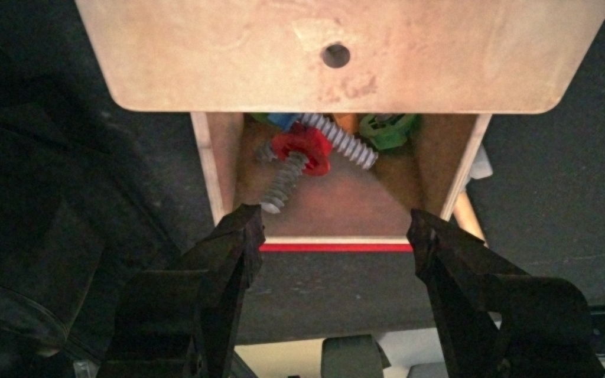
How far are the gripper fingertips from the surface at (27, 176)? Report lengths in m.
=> 0.211 meters.
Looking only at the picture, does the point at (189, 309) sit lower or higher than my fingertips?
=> Lower.
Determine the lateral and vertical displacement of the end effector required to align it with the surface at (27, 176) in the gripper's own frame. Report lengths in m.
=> 0.186 meters left, 0.028 meters down.
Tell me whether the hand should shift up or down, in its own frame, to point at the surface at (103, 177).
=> Down.
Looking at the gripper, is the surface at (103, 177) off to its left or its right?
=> Left.
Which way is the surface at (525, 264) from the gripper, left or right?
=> Right.
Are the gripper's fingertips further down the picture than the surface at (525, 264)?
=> No.
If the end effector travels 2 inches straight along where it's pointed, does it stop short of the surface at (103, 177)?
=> Yes.
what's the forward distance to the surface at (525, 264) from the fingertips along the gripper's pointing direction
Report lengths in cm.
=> 19.0 centimeters.
